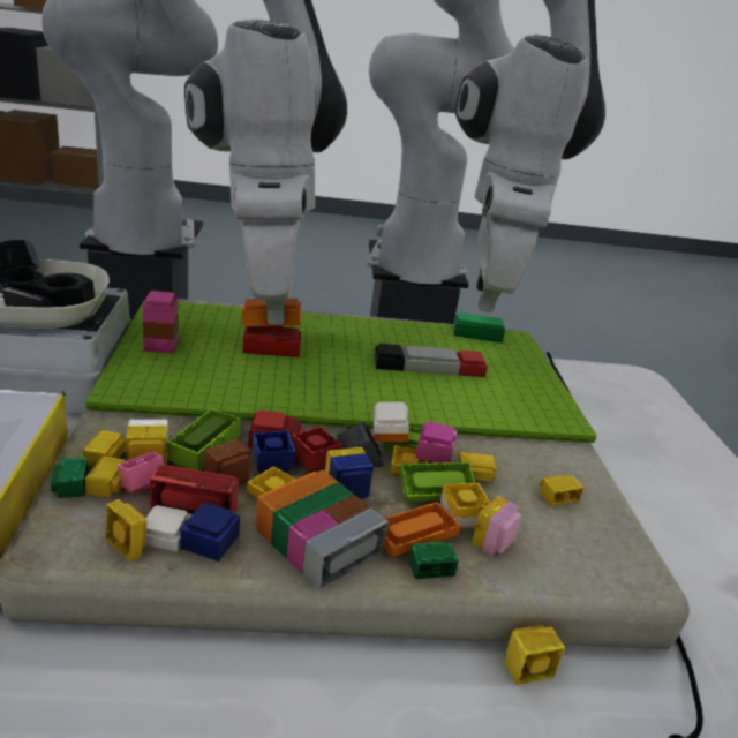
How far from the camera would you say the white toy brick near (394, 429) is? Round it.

24 inches

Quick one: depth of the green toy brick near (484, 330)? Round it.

34 inches

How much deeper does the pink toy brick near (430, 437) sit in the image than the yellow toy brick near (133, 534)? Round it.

5 inches

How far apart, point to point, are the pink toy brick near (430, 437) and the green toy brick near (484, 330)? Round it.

12 inches

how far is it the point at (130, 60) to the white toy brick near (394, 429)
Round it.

30 inches

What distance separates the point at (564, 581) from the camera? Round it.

20 inches

